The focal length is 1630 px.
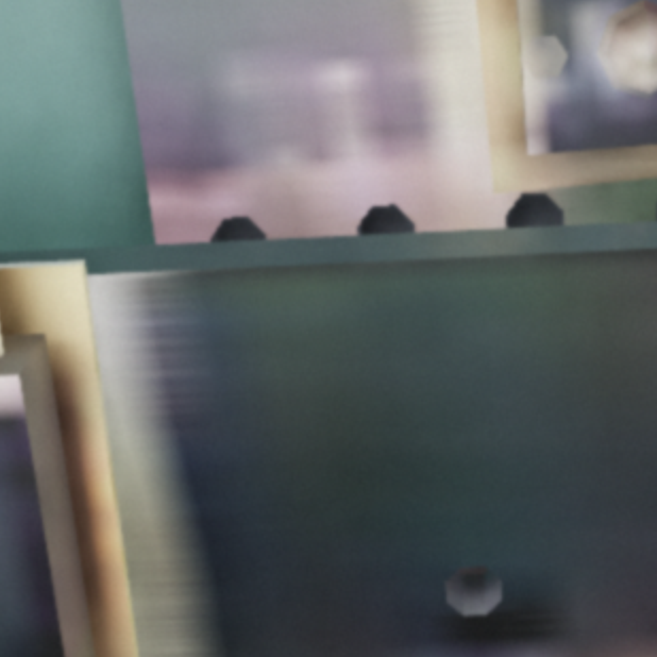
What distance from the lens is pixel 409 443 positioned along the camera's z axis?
73 mm

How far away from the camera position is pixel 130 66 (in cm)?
11.4

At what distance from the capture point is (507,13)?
0.110 meters

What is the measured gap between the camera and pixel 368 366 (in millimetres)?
71

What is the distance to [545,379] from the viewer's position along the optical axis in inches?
2.80

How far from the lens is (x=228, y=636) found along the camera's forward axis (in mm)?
77

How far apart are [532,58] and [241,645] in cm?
4.7

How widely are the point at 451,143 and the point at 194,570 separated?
47 mm

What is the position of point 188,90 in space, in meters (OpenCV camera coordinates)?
(-0.010, -0.016, 0.114)

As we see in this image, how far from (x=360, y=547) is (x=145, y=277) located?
16 millimetres

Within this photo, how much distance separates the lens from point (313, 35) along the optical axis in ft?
0.368

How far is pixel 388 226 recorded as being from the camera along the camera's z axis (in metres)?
0.119

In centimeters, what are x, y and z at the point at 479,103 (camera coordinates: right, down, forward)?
(1.0, -1.5, 11.2)

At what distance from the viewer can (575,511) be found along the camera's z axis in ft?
0.241

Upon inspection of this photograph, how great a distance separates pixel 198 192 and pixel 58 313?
4.6cm

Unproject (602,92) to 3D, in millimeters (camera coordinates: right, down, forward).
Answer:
(18, -15, 106)

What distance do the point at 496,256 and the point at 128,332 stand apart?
1.6cm
